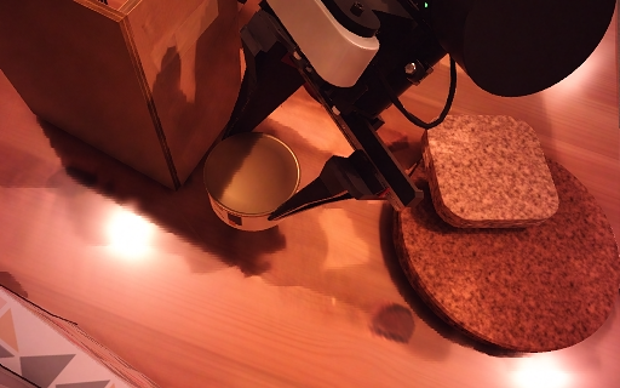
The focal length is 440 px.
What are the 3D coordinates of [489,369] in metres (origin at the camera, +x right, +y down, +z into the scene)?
(0.136, 0.132, 0.329)

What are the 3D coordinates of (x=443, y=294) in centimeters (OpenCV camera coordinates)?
(10.2, 7.6, 33.1)

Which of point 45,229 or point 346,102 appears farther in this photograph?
point 45,229

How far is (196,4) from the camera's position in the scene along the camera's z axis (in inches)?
10.66

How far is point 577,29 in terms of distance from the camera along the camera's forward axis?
17.6 centimetres

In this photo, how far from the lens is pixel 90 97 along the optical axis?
0.982 feet

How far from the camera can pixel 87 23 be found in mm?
227

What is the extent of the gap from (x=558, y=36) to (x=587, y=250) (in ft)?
0.83

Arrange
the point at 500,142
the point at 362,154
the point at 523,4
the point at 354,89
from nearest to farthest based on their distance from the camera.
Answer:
the point at 523,4 < the point at 354,89 < the point at 362,154 < the point at 500,142

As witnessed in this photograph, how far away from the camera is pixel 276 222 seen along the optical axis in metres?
0.32

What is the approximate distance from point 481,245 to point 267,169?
0.18 metres

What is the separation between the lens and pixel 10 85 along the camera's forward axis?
1.301 feet

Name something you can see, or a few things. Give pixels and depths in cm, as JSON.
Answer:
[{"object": "cork coasters", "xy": [474, 182], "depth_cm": 35.0}, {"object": "can", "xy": [254, 167], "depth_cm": 30.9}, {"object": "cork mat", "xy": [442, 317], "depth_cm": 33.6}]

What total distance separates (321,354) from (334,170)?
15.2 centimetres

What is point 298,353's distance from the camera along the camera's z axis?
0.32 meters

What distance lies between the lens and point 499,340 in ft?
1.05

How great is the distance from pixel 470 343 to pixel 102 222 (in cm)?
30.4

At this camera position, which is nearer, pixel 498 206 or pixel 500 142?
pixel 498 206
